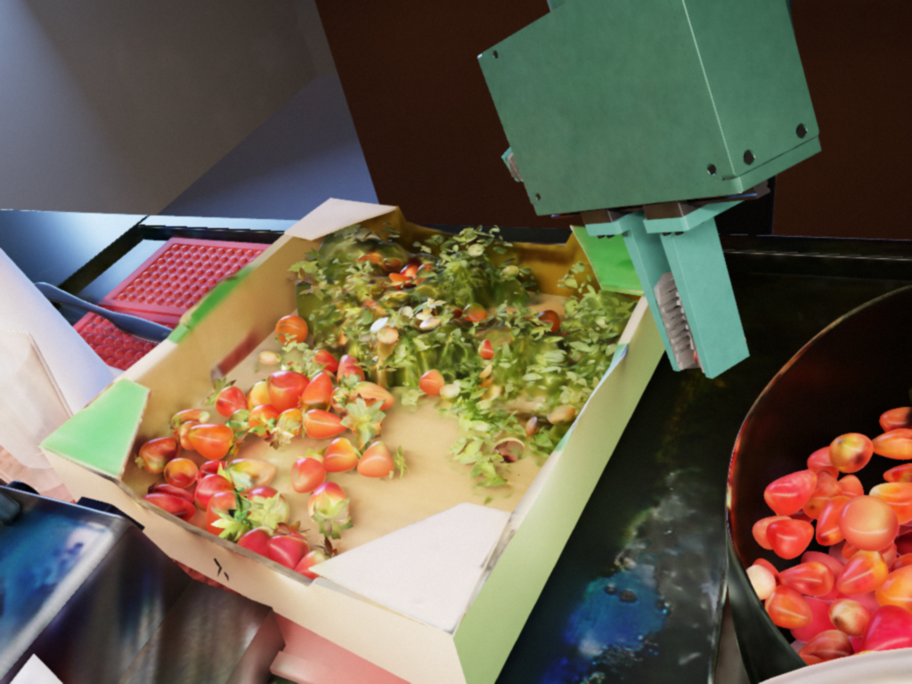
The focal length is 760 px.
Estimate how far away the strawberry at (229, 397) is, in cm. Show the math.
True span ≈ 2.8 cm
Opposite edges: (214, 391), (248, 405)
Apparent span = √((248 - 214)² + (405 - 391)²) = 37 px
Distance from the camera = focal length × true span / apparent span = 760 × 2.8 / 37 = 57.5 cm
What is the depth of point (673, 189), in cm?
29.8
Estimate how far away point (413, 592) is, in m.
0.35
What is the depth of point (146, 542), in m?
0.32
